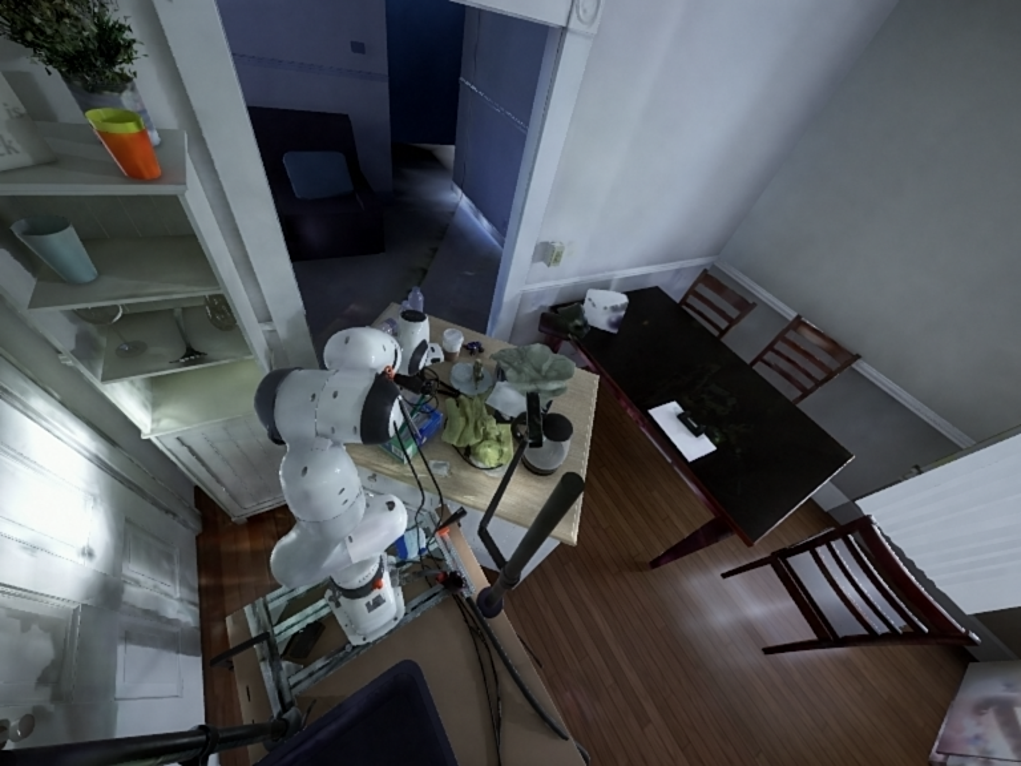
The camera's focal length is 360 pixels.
> Does the blue grey cup @ (55, 250) fit in 0.4 feet of space side to side?
yes
> Please give distance of the orange cup @ (95, 116) from the chair @ (838, 587). (Unit: feet)
8.9
> Give me the depth of the blue grey cup @ (55, 250). (Unit: feet)
2.5
> Calculate the distance from the grey green cloth @ (543, 378) to the blue grey cup @ (55, 250). (Unit: feet)
4.1
